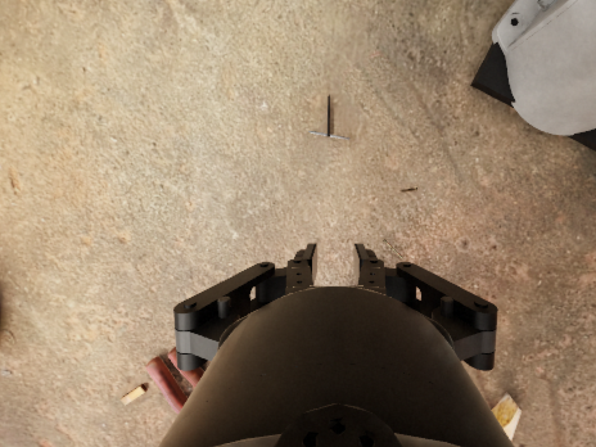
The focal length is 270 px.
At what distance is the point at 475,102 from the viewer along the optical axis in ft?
0.882

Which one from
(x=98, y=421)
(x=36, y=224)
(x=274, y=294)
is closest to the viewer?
(x=274, y=294)

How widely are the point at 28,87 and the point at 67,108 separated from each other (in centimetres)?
4.7

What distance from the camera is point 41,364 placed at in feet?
1.344

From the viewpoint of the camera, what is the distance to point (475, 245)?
0.301m

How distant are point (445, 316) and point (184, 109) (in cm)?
32.5

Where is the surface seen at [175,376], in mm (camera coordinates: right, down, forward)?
(-144, 184, 389)

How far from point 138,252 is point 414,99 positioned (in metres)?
0.370

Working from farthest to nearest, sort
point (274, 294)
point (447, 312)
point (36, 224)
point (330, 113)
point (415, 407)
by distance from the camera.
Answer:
1. point (36, 224)
2. point (330, 113)
3. point (274, 294)
4. point (447, 312)
5. point (415, 407)

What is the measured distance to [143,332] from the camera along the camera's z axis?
38.2 centimetres

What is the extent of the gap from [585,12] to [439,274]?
0.274 meters

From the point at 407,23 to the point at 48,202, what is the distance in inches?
18.17

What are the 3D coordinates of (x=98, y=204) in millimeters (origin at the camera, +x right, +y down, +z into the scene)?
(-226, -27, 354)

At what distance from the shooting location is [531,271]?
0.298 meters

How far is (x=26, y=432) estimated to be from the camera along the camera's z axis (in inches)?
17.07

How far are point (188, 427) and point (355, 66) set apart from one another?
1.057 ft

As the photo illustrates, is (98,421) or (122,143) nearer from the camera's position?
(122,143)

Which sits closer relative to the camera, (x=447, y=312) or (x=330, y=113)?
(x=447, y=312)

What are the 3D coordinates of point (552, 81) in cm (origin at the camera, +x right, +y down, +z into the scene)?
(23.6, -13.0, 20.3)

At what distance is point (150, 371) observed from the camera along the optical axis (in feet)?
1.219

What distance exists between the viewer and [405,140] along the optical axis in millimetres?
288

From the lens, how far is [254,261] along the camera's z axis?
342 millimetres

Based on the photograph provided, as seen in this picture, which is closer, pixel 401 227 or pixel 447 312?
pixel 447 312
